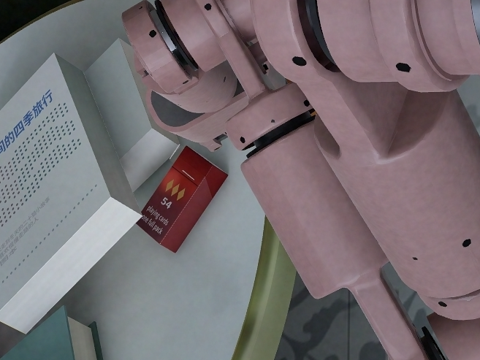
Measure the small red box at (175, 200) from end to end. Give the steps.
Actual span ≈ 8.9 cm
Edges: (151, 237), (205, 157)
Span in the image = √((205 - 151)² + (237 - 157)²) = 97 px
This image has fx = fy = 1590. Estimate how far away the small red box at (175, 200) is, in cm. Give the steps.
Distance = focal length · actual span / span in the image = 1590 · 8.9 / 97 = 145.9 cm
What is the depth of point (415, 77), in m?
0.677
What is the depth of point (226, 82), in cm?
104.4
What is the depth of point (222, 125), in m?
1.139
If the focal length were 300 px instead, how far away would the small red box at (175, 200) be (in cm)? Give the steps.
Distance = focal length · actual span / span in the image = 300 · 8.9 / 97 = 27.5 cm
